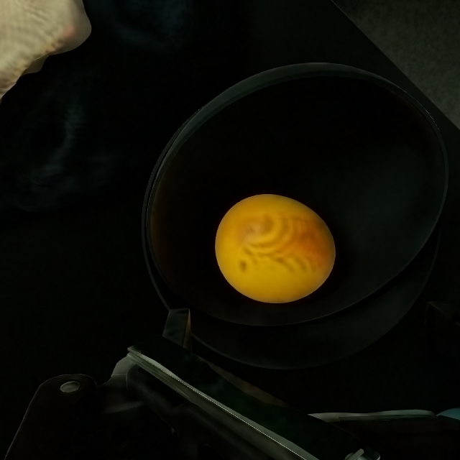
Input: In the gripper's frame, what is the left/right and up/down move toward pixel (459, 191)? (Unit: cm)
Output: To line the gripper up with pixel (459, 191) in its own frame, it should move 13.8 cm right and 2.9 cm up.
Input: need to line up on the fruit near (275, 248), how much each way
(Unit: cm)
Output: Move the gripper 0.1 cm left and 0.8 cm up.
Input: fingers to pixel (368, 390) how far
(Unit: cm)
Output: Around 20.5 cm to pixel (368, 390).
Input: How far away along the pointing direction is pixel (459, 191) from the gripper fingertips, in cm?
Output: Pixel (459, 191) is 13.7 cm ahead.
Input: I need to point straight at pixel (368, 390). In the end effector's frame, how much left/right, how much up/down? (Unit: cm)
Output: The in-plane displacement from the gripper axis to pixel (368, 390) amounts to 8.5 cm right and 12.8 cm down.
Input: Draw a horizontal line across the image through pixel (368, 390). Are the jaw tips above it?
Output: Yes.
